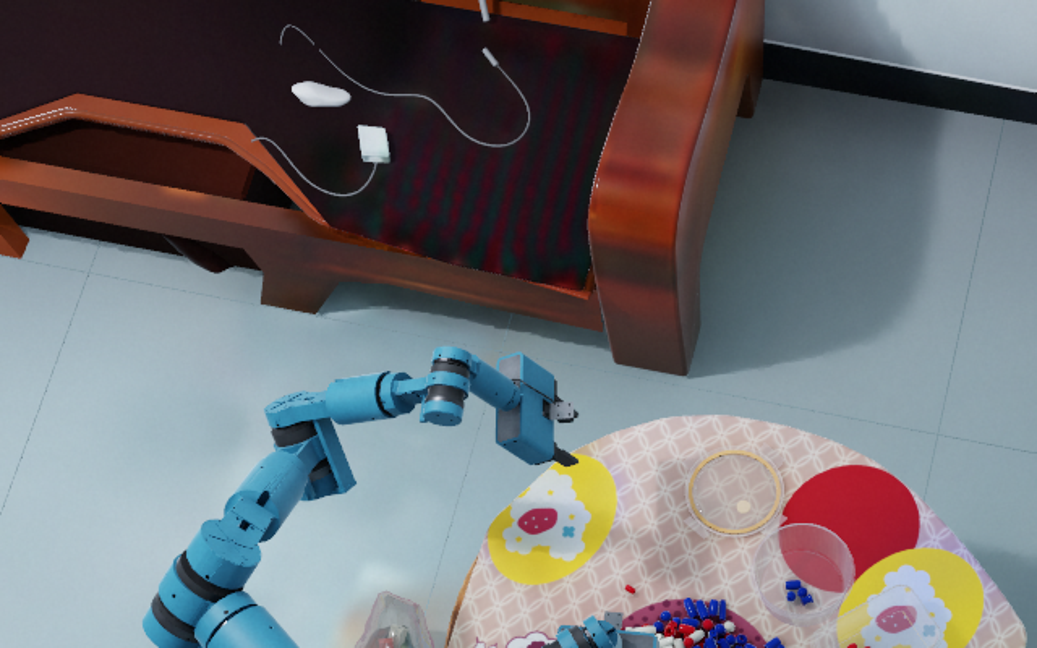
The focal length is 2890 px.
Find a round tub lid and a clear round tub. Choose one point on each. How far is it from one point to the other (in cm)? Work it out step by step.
Round tub lid: pixel (744, 504), depth ≈ 446.8 cm
Clear round tub: pixel (833, 577), depth ≈ 440.0 cm
Offset across the image ≈ 16.9 cm
Depth offset = 446.8 − 440.0 = 6.8 cm
Straight-line distance = √(offset across the image² + depth offset²) = √(16.9² + 6.8²) = 18.2 cm
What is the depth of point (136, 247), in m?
5.403
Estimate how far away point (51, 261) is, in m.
5.417
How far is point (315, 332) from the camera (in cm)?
529.7
